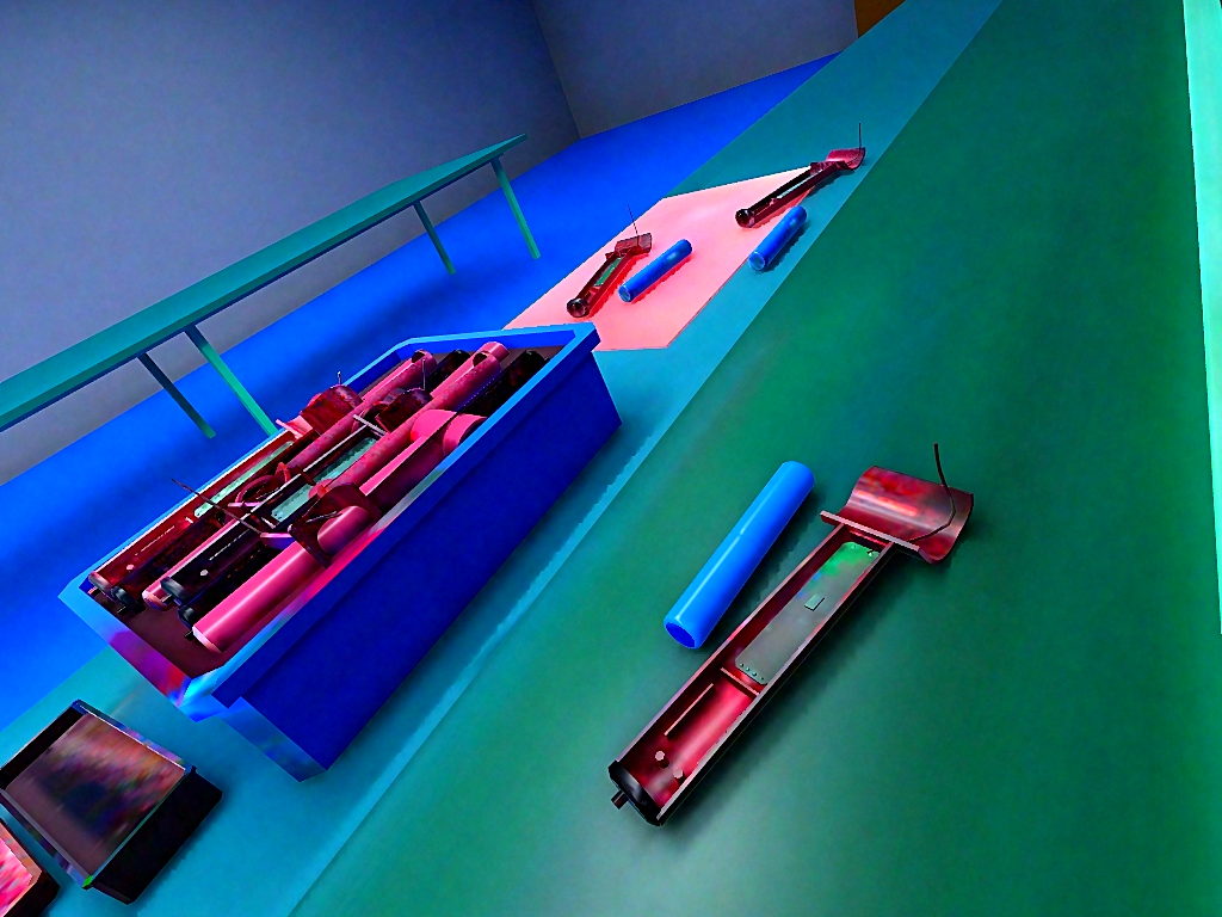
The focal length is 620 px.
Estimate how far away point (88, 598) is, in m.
0.457
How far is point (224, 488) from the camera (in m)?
0.538
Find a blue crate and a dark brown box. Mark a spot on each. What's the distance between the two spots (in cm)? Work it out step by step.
Blue crate: at (312, 566), depth ≈ 39.7 cm
Dark brown box: at (81, 783), depth ≈ 41.3 cm
Gap in the image plane ≈ 22.0 cm
Depth gap = 41.3 − 39.7 = 1.6 cm
Straight-line distance = √(gap in the image plane² + depth gap²) = √(22.0² + 1.6²) = 22.1 cm
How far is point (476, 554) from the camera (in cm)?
44.9
